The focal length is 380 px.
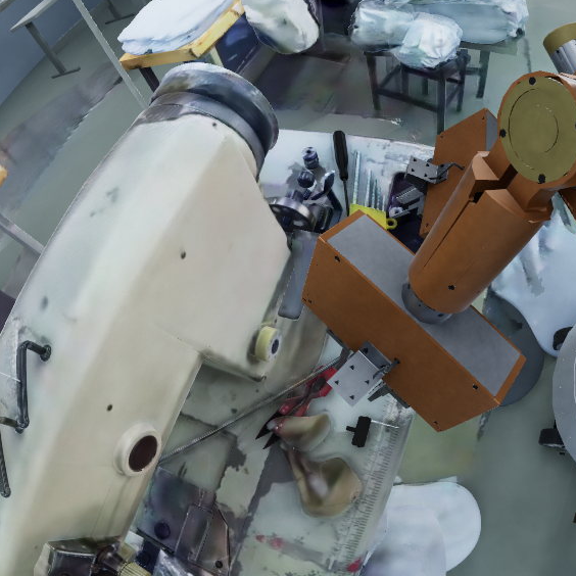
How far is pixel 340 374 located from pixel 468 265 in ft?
0.472

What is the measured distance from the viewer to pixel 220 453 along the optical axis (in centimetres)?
41.2

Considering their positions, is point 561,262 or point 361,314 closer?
point 361,314

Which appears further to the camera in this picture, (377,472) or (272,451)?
(272,451)

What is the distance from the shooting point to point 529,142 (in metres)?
0.119

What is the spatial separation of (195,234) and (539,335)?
117.2 cm

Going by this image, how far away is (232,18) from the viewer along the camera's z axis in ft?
3.992

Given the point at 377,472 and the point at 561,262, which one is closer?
the point at 377,472

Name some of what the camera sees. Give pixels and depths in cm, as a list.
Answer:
- brown curved scrap (334,486): 34.7 cm
- sewing machine handwheel (234,97): 28.5 cm
- red snips (322,380): 41.1 cm
- cream sewing machine dial (270,337): 37.7 cm

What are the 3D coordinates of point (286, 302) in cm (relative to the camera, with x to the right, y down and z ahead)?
(-0.2, 1.5, 39.3)

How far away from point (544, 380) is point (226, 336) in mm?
1127

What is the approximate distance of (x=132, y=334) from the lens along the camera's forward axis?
23.5 cm

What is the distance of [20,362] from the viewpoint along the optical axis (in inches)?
7.05

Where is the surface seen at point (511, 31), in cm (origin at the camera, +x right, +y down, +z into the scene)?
(84.3, -98.1, 104.0)

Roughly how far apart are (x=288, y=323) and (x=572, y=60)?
404 millimetres

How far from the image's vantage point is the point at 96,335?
21.3 cm

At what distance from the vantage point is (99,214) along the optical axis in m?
0.241

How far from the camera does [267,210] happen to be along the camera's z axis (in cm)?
35.3
